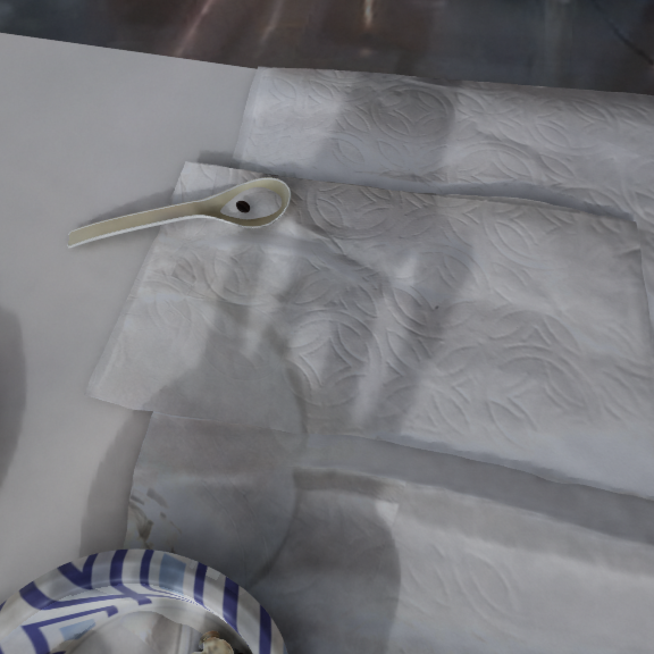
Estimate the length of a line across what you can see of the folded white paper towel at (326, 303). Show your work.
Real size ≈ 28.2 cm
Opposite edges: (139, 270), (653, 361)
Apparent size = √((653 - 139)² + (361 - 270)²) = 522 px
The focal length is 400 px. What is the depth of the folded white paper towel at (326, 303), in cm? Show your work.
Distance = focal length · real size / apparent size = 400 · 28.2 / 522 = 21.6 cm
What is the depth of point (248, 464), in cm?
19.0
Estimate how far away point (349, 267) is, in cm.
23.5
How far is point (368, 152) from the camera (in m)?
0.272
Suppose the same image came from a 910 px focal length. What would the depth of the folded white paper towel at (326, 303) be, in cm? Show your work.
Distance = focal length · real size / apparent size = 910 · 28.2 / 522 = 49.2 cm
